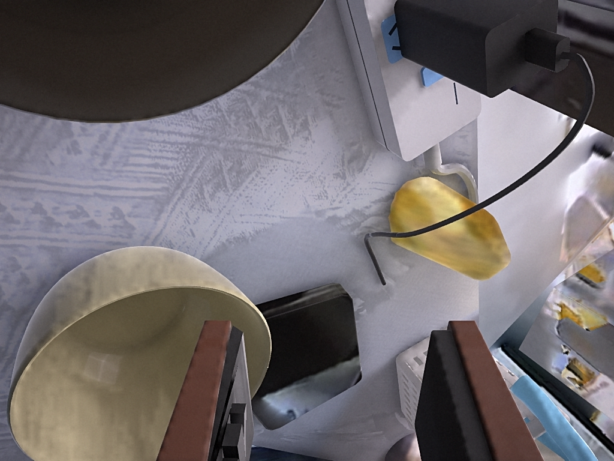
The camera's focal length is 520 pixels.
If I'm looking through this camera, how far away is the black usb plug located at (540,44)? From where the picture was taken, the black usb plug located at (540,44) is about 20 cm away.
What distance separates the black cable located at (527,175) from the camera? The black cable located at (527,175) is at a depth of 22 cm.
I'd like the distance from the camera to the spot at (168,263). From the lens, the spot at (168,263) is about 23 cm away.
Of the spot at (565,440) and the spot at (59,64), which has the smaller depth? Looking at the spot at (565,440) and the spot at (59,64), the camera sits closer to the spot at (59,64).
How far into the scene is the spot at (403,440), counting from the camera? In this image, the depth of the spot at (403,440) is roughly 55 cm.
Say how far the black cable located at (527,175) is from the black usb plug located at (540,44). The distance separating the black cable located at (527,175) and the black usb plug located at (540,44) is roughly 5 cm.
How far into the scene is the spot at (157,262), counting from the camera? From where the picture was taken, the spot at (157,262) is about 23 cm away.
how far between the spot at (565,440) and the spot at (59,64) The estimated distance from the spot at (59,64) to the spot at (565,440) is 38 cm.
